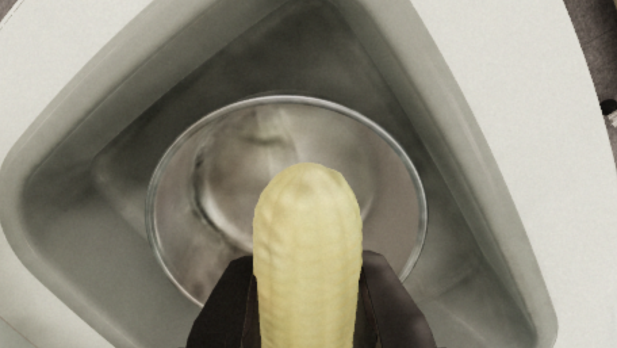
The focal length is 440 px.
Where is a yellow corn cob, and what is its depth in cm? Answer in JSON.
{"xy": [295, 267], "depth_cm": 11.2}
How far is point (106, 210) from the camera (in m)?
0.22
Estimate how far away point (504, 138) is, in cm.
14.2
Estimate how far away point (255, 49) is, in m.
0.19
